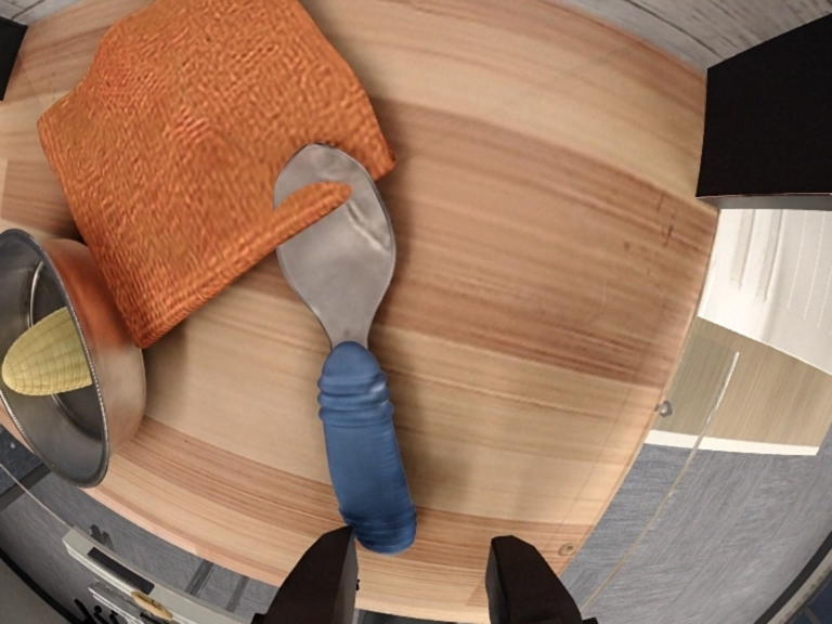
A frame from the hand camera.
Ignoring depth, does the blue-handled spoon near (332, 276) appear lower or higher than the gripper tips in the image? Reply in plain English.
In the image, the blue-handled spoon near (332, 276) appears higher than the gripper tips.
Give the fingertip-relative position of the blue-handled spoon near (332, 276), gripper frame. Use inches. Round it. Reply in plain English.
To get to the blue-handled spoon near (332, 276): 1 inch to the left, 3 inches up and 0 inches forward.
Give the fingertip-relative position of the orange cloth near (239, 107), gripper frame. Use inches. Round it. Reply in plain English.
To get to the orange cloth near (239, 107): 2 inches to the left, 5 inches up and 0 inches forward.
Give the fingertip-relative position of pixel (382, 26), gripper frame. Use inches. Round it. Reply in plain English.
To get to pixel (382, 26): 0 inches to the left, 6 inches up and 0 inches forward.
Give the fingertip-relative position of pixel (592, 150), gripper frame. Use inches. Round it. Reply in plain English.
To get to pixel (592, 150): 2 inches to the right, 5 inches up and 0 inches forward.
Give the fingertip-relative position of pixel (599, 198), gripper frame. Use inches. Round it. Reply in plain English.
To get to pixel (599, 198): 2 inches to the right, 4 inches up and 0 inches forward.
